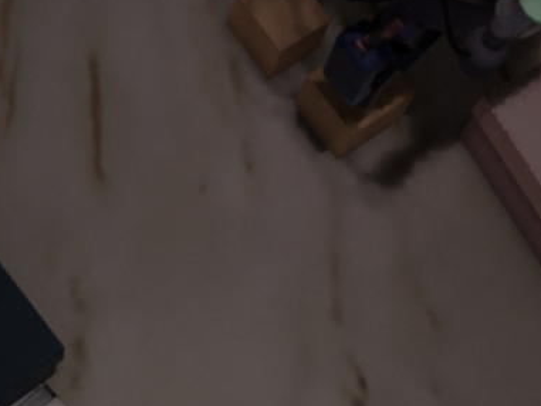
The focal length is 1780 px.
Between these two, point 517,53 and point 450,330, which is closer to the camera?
point 450,330

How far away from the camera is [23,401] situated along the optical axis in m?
1.087

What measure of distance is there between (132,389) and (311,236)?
0.155 meters

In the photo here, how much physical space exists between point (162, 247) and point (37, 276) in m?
0.082

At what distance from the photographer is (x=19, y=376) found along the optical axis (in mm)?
1014

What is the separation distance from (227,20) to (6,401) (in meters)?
0.299

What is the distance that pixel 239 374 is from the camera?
3.642 ft

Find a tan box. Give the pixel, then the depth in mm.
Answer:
[273, 30], 1137 mm

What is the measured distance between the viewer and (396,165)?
3.853 feet

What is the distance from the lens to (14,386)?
1016 millimetres

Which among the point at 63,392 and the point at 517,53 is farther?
the point at 517,53

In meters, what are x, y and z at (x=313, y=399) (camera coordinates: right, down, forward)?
(0.026, 0.123, 1.113)

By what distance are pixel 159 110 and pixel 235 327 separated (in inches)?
6.01

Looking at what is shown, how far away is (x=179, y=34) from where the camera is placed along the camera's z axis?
117.9 centimetres

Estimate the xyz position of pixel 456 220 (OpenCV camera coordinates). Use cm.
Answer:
(12.1, 1.2, 116.8)

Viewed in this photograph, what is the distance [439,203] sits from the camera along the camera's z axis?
3.840 ft

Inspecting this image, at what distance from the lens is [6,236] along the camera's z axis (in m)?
1.114

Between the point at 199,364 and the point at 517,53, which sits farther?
the point at 517,53
